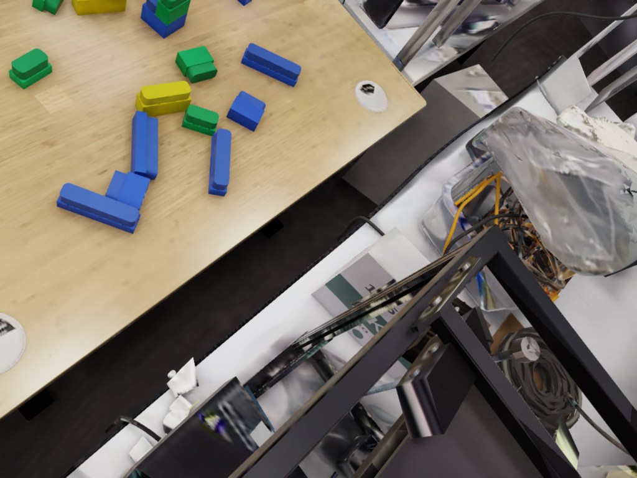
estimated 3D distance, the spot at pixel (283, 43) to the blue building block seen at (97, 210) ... 61.4 cm.
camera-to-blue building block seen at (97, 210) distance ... 83.6 cm.
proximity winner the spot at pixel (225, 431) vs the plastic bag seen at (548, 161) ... The spot at pixel (225, 431).
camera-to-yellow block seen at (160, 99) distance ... 94.8 cm.
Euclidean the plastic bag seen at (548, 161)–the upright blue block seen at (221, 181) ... 56.0 cm.
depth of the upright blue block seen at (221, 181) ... 94.9 cm.
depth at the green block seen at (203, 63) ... 104.7 cm.
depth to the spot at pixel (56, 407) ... 139.3 cm.
